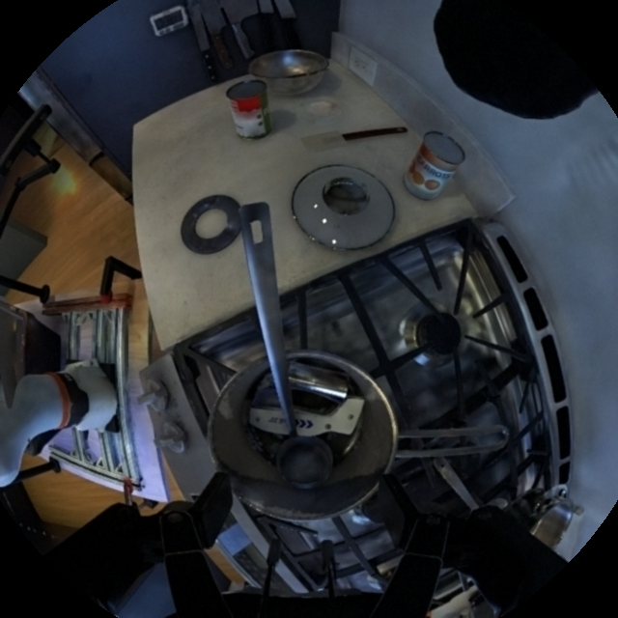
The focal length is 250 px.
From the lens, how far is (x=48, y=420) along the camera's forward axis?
240mm

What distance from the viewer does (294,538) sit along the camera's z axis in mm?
309

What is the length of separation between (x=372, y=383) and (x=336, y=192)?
292 mm

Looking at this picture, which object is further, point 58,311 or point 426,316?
point 58,311

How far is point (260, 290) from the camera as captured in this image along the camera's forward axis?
0.544ft

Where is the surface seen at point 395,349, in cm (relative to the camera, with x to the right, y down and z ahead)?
(13.8, 6.4, 38.1)

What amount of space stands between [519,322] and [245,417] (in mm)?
446

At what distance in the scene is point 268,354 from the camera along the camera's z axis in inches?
7.74

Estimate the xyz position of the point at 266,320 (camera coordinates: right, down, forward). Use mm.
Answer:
(-31, 8, 179)

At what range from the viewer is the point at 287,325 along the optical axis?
38.3 centimetres

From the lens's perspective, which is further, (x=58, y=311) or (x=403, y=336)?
(x=58, y=311)

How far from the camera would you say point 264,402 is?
29.4 cm

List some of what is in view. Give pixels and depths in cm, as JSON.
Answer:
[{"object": "glass lid", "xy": [341, 202], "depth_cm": 35.8}, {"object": "food can", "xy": [433, 161], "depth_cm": 30.6}, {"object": "metal serving utensil", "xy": [301, 451], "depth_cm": 27.6}]

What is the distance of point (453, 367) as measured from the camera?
1.229 ft

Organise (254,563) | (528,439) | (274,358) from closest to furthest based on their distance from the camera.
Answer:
(274,358), (254,563), (528,439)

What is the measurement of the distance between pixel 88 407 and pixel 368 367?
0.568 m

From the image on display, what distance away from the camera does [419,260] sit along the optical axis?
0.390 m

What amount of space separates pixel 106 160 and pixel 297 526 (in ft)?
3.470
